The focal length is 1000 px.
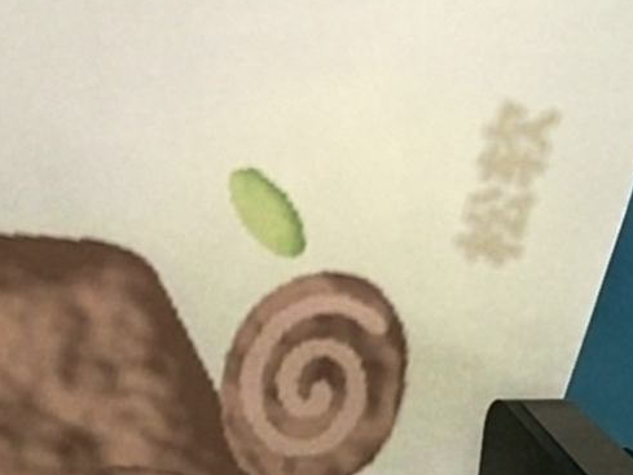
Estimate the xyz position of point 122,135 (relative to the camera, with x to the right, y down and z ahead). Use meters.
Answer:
(-0.020, -0.011, 0.106)

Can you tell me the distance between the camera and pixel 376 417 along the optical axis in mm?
117

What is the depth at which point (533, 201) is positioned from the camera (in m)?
0.11

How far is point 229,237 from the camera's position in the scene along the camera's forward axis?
0.11m

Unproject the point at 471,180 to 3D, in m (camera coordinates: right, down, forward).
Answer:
(0.016, -0.006, 0.112)

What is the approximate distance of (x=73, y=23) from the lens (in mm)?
102

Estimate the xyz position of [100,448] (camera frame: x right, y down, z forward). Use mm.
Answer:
(-25, 24, 113)

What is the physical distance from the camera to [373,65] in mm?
108

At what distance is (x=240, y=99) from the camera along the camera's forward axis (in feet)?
0.35

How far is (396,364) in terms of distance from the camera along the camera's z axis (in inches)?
4.55

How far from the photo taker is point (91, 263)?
10.8 centimetres

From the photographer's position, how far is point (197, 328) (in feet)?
0.36
